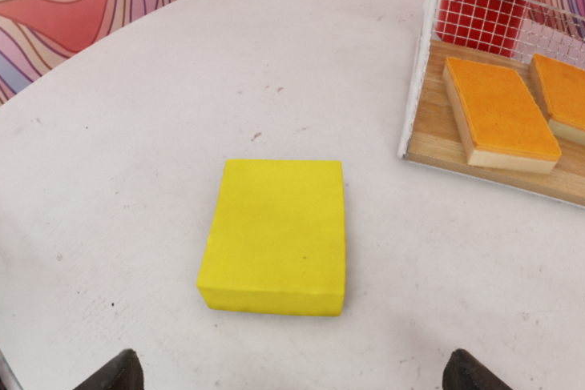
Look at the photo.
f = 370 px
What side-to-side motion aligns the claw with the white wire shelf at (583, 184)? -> 0.209 m to the right
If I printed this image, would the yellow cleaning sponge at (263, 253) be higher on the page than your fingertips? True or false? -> True
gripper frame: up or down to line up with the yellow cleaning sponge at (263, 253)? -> Down
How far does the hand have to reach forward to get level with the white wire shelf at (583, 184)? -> 0.131 m
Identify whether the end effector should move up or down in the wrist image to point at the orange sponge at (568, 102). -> Up
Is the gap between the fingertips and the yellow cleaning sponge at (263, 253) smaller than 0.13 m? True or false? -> True
